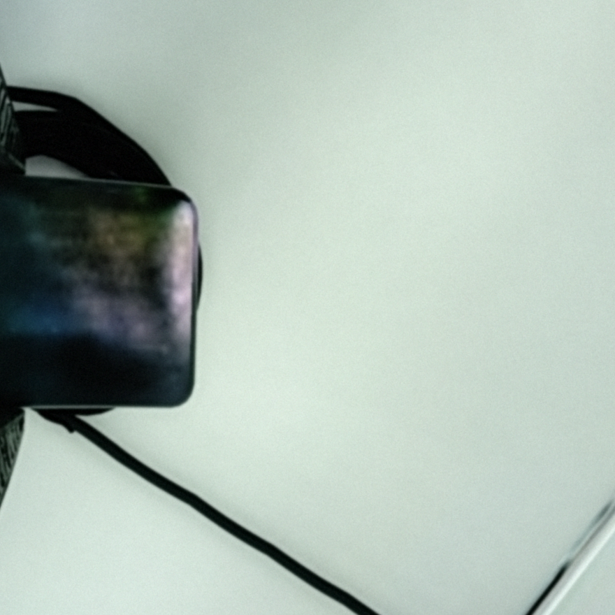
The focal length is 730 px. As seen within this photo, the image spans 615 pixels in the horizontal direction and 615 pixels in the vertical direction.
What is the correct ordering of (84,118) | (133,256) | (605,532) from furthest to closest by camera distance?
(605,532)
(84,118)
(133,256)

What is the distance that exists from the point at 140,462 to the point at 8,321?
0.081 meters

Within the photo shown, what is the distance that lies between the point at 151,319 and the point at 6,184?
0.050 metres

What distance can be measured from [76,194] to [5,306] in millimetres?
34

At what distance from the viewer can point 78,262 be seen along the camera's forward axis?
184 mm

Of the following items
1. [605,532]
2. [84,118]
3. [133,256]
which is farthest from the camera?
[605,532]

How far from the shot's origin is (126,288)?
0.615ft

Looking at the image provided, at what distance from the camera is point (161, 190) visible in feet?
0.620

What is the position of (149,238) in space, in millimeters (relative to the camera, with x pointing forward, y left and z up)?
(186, 41, 18)

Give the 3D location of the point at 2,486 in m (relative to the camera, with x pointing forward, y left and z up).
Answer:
(0.167, 0.071, -0.042)

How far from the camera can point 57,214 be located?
18.0 cm

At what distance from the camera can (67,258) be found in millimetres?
183

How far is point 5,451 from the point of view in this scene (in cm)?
16.8

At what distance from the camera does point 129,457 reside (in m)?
0.243

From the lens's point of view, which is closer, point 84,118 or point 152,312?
point 152,312

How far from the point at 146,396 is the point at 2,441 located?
0.040m

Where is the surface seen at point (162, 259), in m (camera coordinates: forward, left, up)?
(0.188, 0.038, 0.012)

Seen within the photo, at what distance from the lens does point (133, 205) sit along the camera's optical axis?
18.4 cm

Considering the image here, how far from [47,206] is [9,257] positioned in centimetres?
1.6

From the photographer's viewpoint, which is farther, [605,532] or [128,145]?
[605,532]

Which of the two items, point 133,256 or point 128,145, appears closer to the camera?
point 133,256

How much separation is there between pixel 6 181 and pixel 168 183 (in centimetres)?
6.0

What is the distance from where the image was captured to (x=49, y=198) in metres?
0.180
